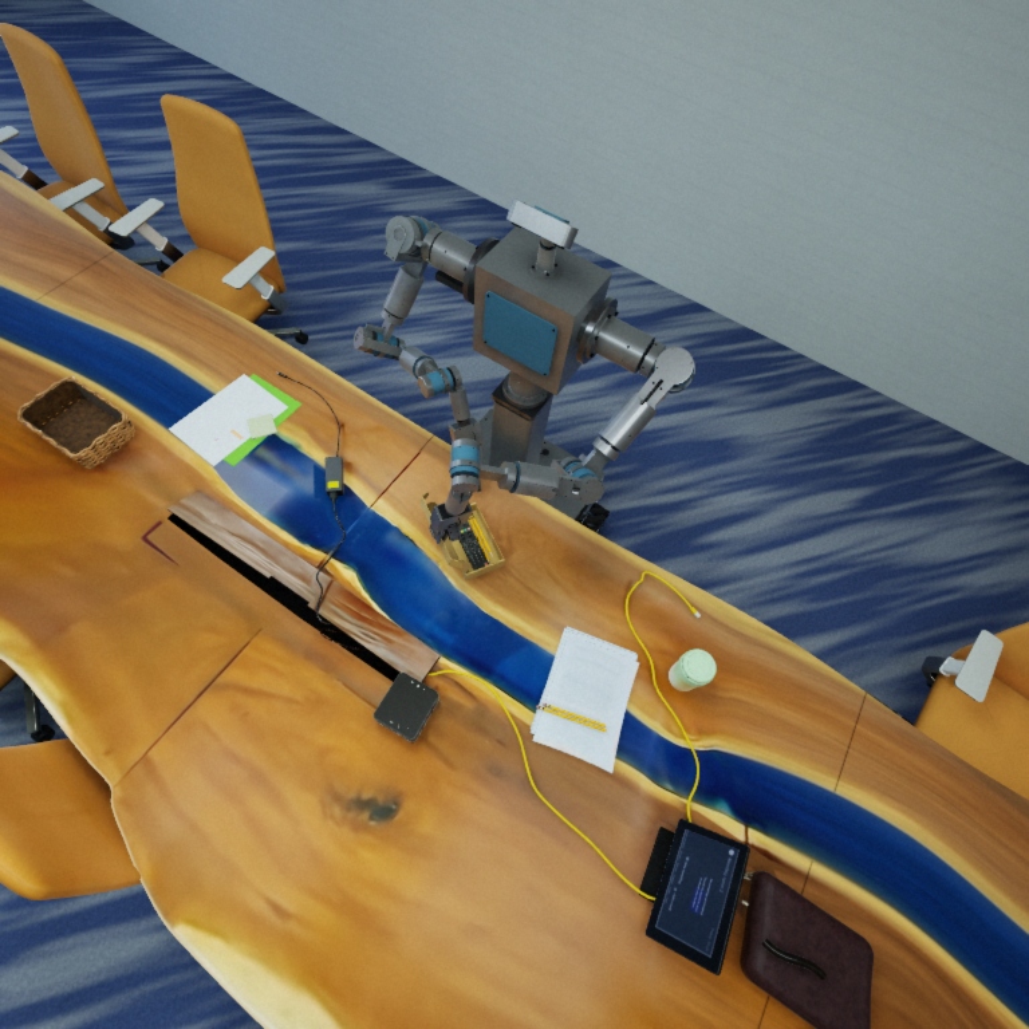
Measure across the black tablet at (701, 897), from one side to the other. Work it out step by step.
Real span ≈ 22.5 cm
Edges: (642, 882), (736, 906)
Span in the image = √((736 - 642)² + (906 - 882)²) = 97 px
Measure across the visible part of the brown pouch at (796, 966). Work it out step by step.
Real span ≈ 21.7 cm
Edges: (774, 999), (831, 916)
Span in the image = √((831 - 774)² + (999 - 916)²) = 101 px
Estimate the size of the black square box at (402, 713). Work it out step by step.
Real span ≈ 13.3 cm
Edges: (392, 731), (422, 682)
Span in the image = √((422 - 392)² + (731 - 682)²) = 57 px
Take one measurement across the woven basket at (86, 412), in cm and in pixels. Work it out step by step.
Real span ≈ 20.7 cm
Edges: (58, 448), (98, 392)
Span in the image = √((98 - 58)² + (448 - 392)²) = 69 px
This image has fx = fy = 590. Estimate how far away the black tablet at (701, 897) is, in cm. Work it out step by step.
Depth = focal length · real span / span in the image = 590 · 22.5 / 97 = 136.9 cm
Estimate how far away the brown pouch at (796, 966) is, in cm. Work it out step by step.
Depth = focal length · real span / span in the image = 590 · 21.7 / 101 = 126.8 cm
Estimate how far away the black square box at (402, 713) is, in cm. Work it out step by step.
Depth = focal length · real span / span in the image = 590 · 13.3 / 57 = 137.7 cm
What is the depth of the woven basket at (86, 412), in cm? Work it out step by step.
Depth = focal length · real span / span in the image = 590 · 20.7 / 69 = 177.0 cm
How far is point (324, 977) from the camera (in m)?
1.245
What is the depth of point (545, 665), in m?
1.595
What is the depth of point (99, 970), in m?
1.755
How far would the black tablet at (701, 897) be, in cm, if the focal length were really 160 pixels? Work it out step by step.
Depth = focal length · real span / span in the image = 160 · 22.5 / 97 = 37.1 cm
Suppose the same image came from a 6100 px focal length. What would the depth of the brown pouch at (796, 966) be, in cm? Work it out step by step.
Depth = focal length · real span / span in the image = 6100 · 21.7 / 101 = 1310.6 cm
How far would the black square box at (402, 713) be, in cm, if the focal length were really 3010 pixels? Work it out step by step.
Depth = focal length · real span / span in the image = 3010 · 13.3 / 57 = 702.3 cm
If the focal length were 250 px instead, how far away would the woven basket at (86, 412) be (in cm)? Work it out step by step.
Depth = focal length · real span / span in the image = 250 · 20.7 / 69 = 75.0 cm
